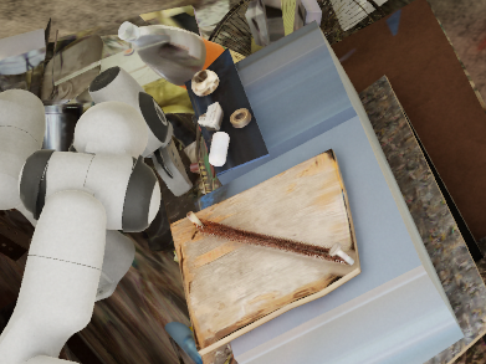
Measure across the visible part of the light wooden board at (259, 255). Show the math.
True size ≈ 29.0 cm
Endpoints: (184, 289), (351, 214)
Size in pixels = √((351 - 184)² + (289 - 214)²) = 183 px
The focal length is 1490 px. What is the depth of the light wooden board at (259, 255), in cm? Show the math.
Distance = focal length · true size / size in pixels = 1490 · 29.0 / 183 = 236.1 cm
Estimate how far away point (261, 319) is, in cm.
221.4
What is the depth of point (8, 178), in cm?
255.1
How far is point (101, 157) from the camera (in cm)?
227.4
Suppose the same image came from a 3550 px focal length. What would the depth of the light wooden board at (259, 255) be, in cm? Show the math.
Distance = focal length · true size / size in pixels = 3550 · 29.0 / 183 = 562.6 cm
